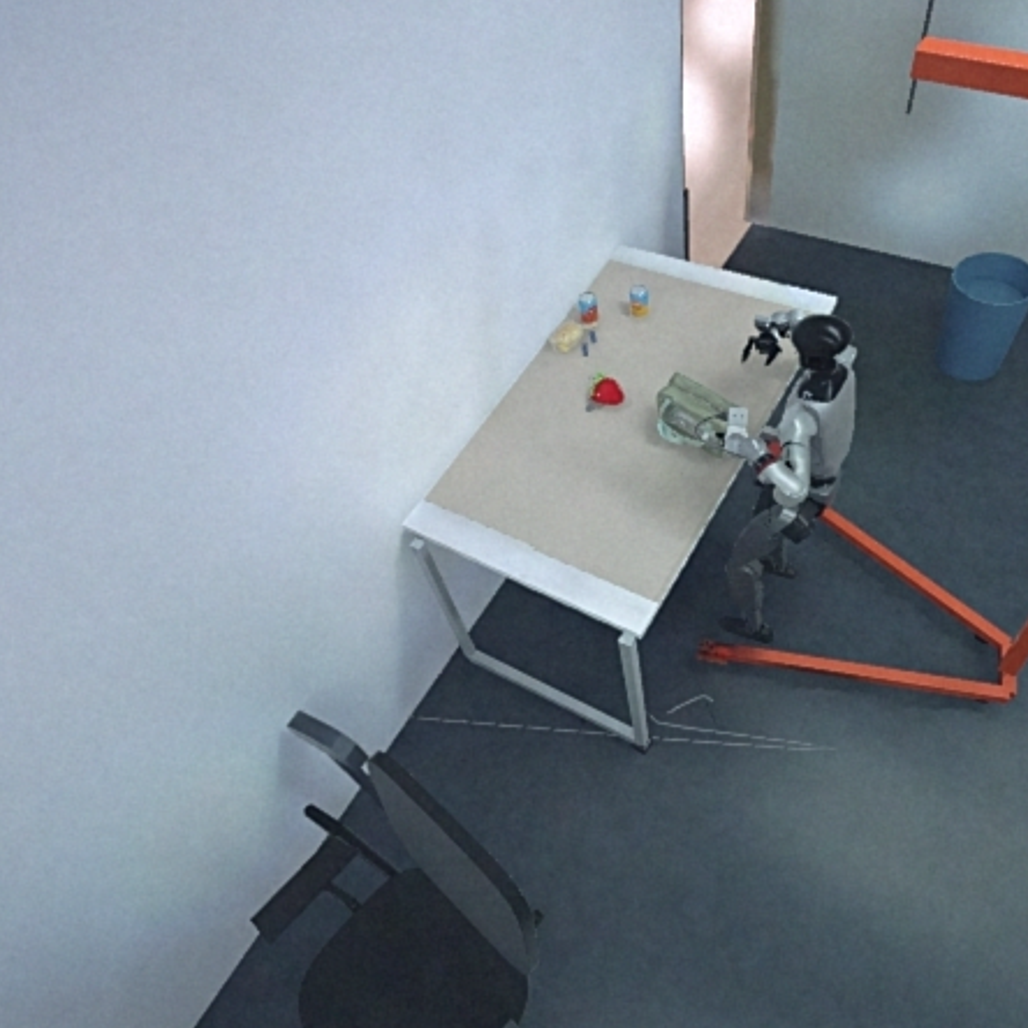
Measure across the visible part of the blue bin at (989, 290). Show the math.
True size ≈ 28.9 cm
Edges: (947, 297), (1015, 332)
Apparent size = √((1015 − 947)² + (332 − 297)²) = 76 px
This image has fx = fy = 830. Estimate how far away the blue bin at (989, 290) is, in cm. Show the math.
Distance from the camera = focal length × true size / apparent size = 830 × 28.9 / 76 = 315.6 cm
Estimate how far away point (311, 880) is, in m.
1.91
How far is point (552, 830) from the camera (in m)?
2.58
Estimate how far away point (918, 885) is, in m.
2.37
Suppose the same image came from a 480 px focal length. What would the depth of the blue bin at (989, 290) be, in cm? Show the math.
Distance from the camera = focal length × true size / apparent size = 480 × 28.9 / 76 = 182.5 cm
